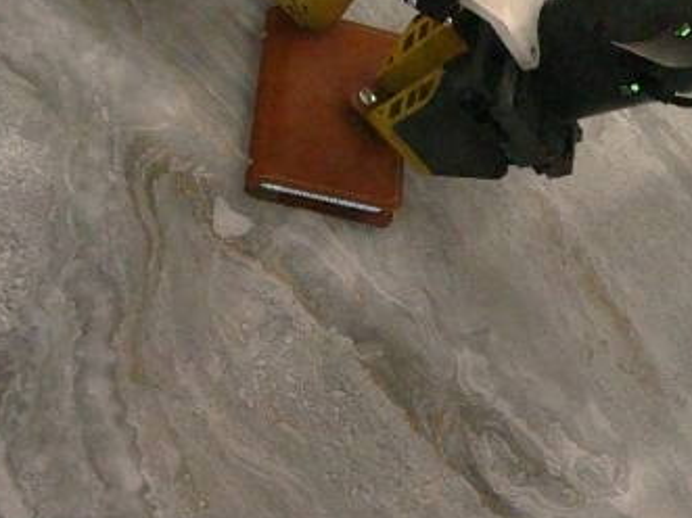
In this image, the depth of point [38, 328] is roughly 0.657 m.
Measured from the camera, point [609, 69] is 0.644 m away.
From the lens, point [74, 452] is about 0.638 m away.
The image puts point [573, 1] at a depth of 0.573 m.
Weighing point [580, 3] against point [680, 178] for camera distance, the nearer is point [580, 3].
